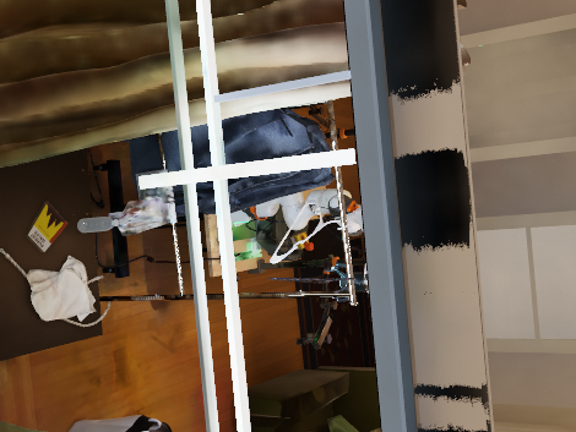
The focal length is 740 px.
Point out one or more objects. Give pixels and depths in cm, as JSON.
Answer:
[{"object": "book", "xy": [45, 220], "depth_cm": 298.6}, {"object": "clothes rack", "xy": [352, 301], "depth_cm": 264.7}, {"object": "white hanger", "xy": [321, 224], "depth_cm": 269.7}, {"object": "white cloth", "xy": [69, 301], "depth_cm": 301.8}]

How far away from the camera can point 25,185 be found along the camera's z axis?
2.93m

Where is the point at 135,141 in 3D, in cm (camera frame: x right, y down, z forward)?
(-64.1, -31.4, 313.9)

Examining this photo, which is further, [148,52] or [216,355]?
[216,355]

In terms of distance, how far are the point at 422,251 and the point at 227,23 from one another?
31.07 inches

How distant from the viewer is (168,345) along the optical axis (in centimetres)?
427.1

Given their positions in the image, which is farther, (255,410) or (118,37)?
(255,410)

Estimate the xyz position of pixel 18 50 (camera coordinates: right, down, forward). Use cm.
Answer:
(-81.0, -49.8, 225.5)

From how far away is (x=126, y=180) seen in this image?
13.377 feet

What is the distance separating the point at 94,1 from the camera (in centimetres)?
220.4

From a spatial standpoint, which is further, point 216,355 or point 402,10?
point 216,355

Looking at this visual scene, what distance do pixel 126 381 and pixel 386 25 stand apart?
297.4 cm

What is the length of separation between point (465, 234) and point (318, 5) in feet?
2.27

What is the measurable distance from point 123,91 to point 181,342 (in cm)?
257.6

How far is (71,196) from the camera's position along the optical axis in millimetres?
3133

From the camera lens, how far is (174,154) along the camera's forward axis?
2914 millimetres

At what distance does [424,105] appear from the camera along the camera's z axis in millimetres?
1476

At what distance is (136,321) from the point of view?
4.06m
